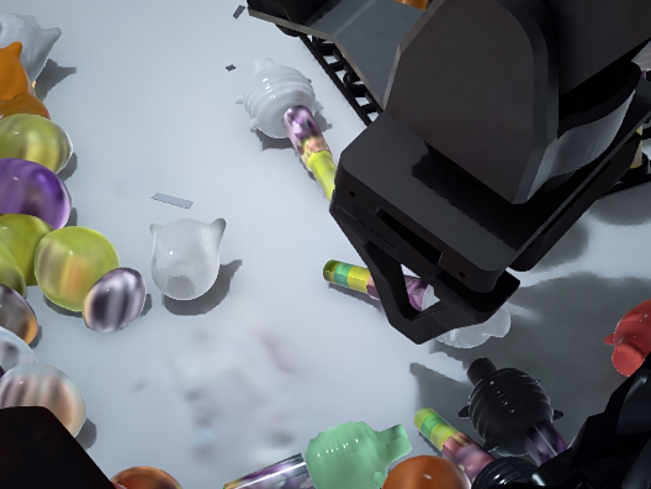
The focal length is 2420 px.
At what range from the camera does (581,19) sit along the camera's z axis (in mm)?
697

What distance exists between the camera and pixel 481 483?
796 millimetres

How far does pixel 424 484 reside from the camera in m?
0.796

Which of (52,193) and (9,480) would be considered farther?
(52,193)

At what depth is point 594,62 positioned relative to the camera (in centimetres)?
70.5

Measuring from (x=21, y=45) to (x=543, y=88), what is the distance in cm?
36.7

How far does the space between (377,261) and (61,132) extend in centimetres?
21.1

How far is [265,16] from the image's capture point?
824mm

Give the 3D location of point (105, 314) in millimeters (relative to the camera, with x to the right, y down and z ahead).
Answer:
(-83, 26, 910)

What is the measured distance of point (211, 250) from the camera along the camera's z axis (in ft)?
3.011

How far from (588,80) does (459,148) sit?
0.045 meters

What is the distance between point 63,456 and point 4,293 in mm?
310

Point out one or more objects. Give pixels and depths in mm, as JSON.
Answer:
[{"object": "black-capped tube", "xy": [501, 408], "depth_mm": 820}]

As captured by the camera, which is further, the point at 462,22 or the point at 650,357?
the point at 462,22

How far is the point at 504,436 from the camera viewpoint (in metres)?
0.821

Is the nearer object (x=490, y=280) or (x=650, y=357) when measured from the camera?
(x=650, y=357)

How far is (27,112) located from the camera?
1.005 meters

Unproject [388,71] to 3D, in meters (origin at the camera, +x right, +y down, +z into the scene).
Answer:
(0.021, -0.057, 0.801)
